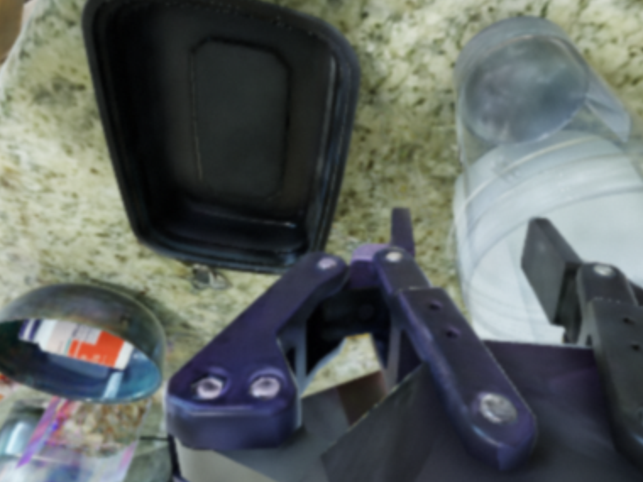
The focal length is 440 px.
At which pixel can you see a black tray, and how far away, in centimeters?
(268, 102), 29.4 centimeters

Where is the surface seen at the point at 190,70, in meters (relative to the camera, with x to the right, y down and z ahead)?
(-0.085, -0.114, 0.285)

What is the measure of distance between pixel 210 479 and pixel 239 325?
0.027 m

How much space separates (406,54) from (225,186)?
179mm

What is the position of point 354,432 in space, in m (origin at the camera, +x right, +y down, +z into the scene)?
(0.006, 0.031, 0.077)

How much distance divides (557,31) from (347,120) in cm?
12.5

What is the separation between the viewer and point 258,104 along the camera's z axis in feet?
0.972

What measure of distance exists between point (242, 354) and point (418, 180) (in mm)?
275

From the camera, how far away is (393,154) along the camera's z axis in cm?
32.2

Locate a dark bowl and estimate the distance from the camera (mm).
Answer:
[97,310], 452 mm

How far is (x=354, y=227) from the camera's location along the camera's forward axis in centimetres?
38.9

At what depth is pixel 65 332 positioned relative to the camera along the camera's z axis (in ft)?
1.583

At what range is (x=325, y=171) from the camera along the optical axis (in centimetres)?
30.3

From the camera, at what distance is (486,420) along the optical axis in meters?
0.070

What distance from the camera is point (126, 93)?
27.2 cm

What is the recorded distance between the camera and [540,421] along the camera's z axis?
0.254 feet
